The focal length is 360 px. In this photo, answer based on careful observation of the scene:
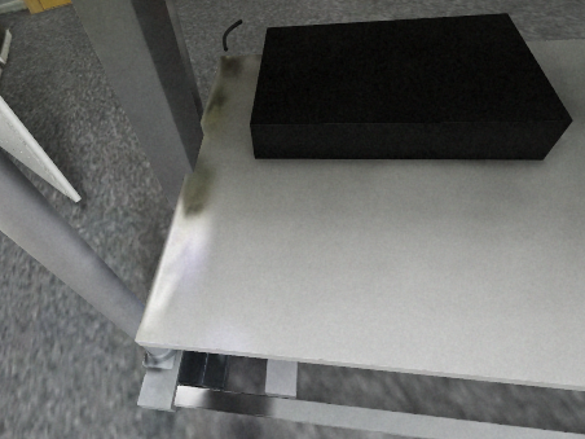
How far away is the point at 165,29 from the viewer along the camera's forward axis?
1.240 feet

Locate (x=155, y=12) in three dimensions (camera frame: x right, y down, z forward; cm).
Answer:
(-14.5, -21.8, 35.3)

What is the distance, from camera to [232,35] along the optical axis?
1352 millimetres

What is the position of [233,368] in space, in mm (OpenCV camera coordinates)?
(-115, 275, 670)

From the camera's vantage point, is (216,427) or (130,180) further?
(130,180)

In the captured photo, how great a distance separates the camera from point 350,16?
1.39 meters

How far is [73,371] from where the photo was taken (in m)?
0.66

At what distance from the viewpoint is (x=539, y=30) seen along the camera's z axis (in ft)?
4.17

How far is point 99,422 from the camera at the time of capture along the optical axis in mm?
614

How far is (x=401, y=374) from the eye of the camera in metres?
0.67

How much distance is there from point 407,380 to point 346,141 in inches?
17.33

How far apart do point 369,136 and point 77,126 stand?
3.366 ft

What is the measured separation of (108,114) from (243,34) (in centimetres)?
61.2

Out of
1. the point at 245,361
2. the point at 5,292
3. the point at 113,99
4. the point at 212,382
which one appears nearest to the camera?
the point at 212,382

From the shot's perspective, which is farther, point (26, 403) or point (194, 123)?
point (26, 403)

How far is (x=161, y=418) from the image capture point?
62.1 cm

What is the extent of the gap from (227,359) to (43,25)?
178.2cm

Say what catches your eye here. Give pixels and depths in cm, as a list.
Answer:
- black box (372, 92): 48.1 cm
